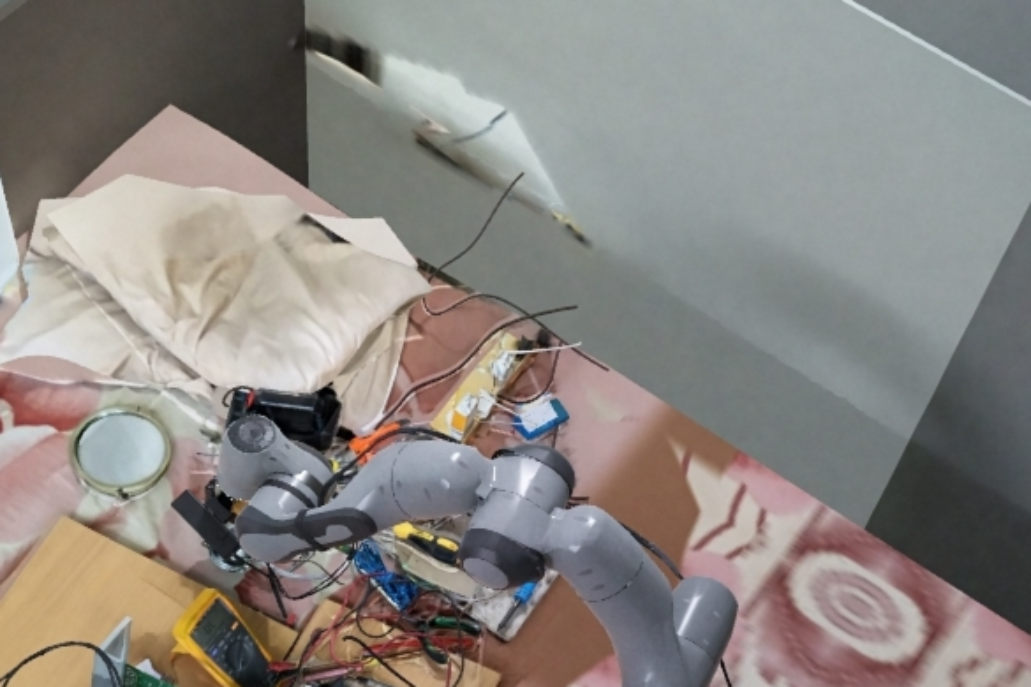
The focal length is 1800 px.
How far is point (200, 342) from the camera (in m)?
3.079
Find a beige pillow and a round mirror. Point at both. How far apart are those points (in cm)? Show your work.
Beige pillow: at (312, 298), depth ≈ 309.8 cm
Round mirror: at (127, 471), depth ≈ 302.1 cm
Gap across the image ≈ 42.1 cm
Depth gap = 309.8 - 302.1 = 7.7 cm
Total distance = √(gap across the image² + depth gap²) = √(42.1² + 7.7²) = 42.8 cm
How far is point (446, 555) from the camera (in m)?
2.976
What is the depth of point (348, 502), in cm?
250.9
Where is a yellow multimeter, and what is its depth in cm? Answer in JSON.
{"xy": [205, 636], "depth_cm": 273.3}
